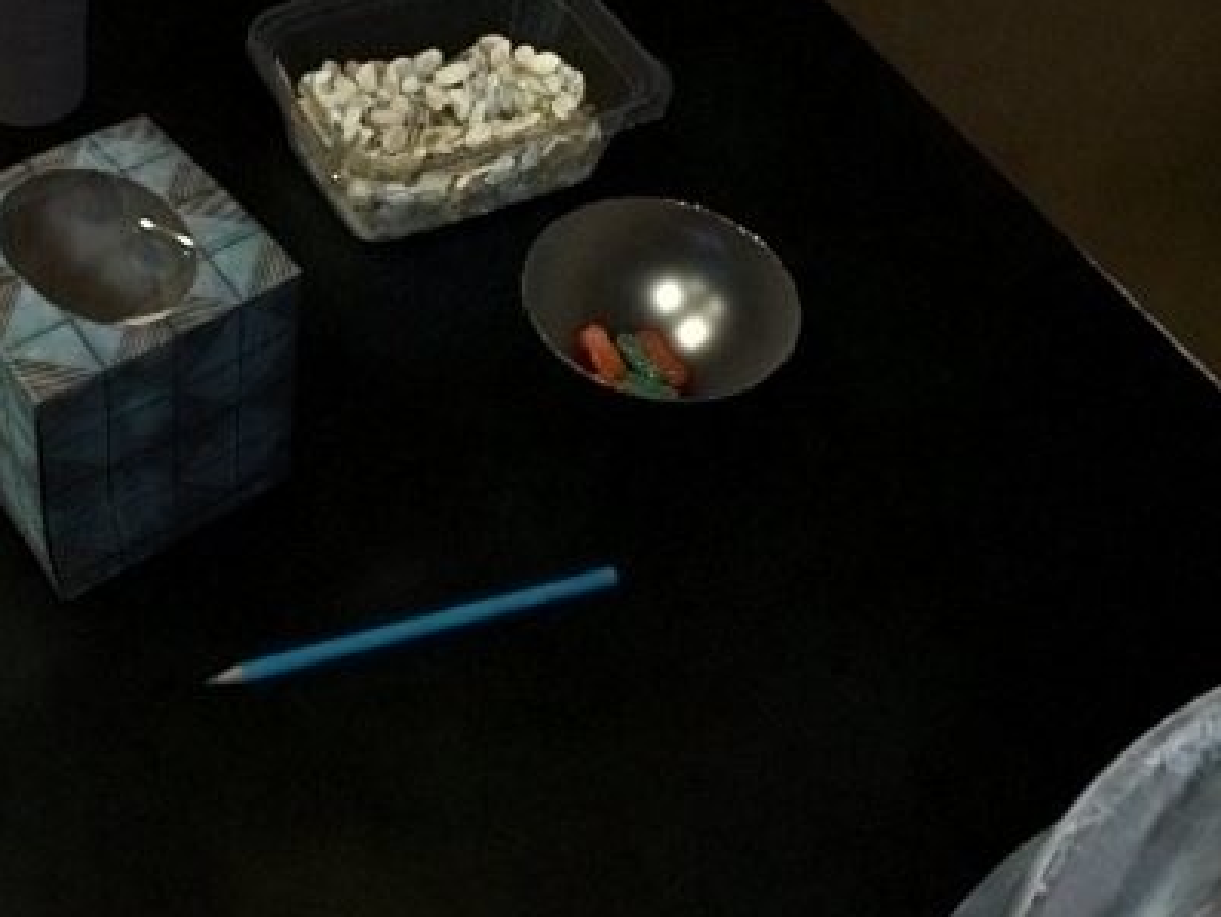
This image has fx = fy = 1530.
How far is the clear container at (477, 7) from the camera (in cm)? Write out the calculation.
Physical size: about 18.4 cm
Opposite edges: (289, 136), (630, 33)
Apparent size = sqrt((630 - 289)^2 + (136 - 33)^2) = 356 px
Distance from the camera = focal length * physical size / apparent size = 1530 * 18.4 / 356 = 79.1 cm
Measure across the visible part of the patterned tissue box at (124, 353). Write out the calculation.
Physical size: about 16.8 cm
Opposite edges: (21, 162), (214, 520)
Apparent size = sqrt((214 - 21)^2 + (520 - 162)^2) = 407 px
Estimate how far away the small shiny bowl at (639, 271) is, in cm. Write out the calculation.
Physical size: about 12.2 cm
Opposite edges: (524, 314), (799, 314)
Apparent size = 799 - 524 = 275 px
Distance from the camera = focal length * physical size / apparent size = 1530 * 12.2 / 275 = 67.9 cm
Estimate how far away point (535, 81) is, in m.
0.801
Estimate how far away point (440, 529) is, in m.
0.657
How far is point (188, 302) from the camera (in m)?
0.557
